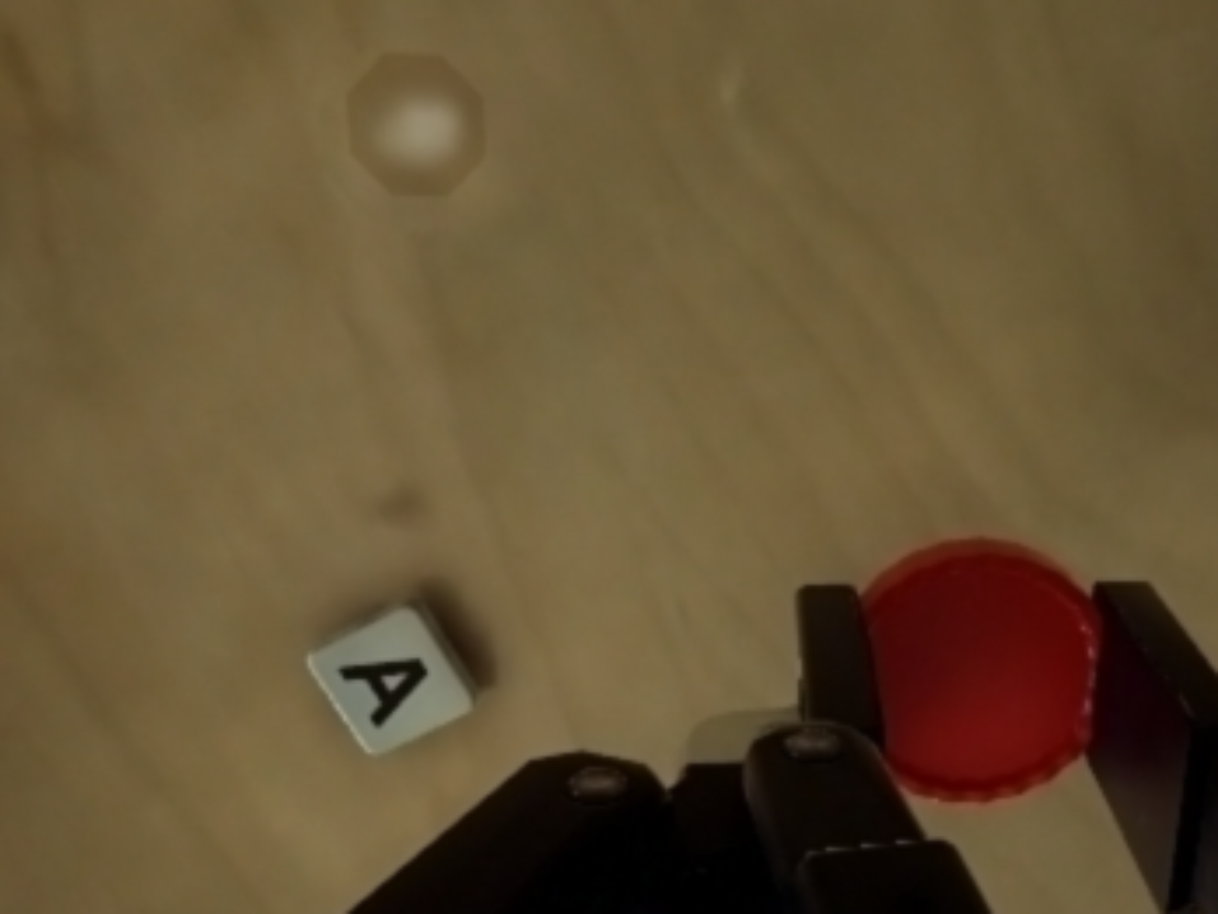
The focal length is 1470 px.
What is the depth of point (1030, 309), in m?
0.203
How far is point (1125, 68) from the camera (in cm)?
19.2
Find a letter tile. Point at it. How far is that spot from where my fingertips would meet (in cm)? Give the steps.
Where the fingertips would meet: pixel (969, 657), depth ≈ 17.3 cm
Letter tile: pixel (407, 684), depth ≈ 21.4 cm
Ahead = object depth − fingertip depth = 21.4 − 17.3 = 4.1 cm
Right of the fingertips ≈ -7.6 cm
Down from the fingertips ≈ 0.6 cm
Straight-line distance = √(ahead² + right² + down²) = √(4.1² + (-7.6)² + 0.6²) = 8.7 cm
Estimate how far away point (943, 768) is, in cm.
17.4
